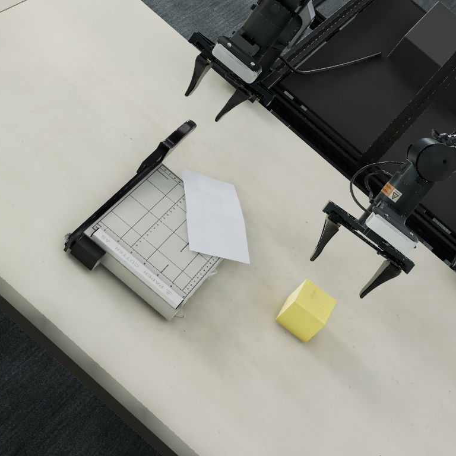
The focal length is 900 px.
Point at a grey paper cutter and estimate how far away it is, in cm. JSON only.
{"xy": [155, 218], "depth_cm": 137.1}
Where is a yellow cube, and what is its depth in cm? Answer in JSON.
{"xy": [310, 301], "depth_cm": 138.5}
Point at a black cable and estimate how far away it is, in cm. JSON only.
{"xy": [303, 72], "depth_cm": 183.5}
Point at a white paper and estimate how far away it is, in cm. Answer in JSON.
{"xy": [206, 212], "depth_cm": 142.4}
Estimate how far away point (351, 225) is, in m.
1.38
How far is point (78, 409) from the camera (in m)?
2.02
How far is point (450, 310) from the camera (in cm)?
162.2
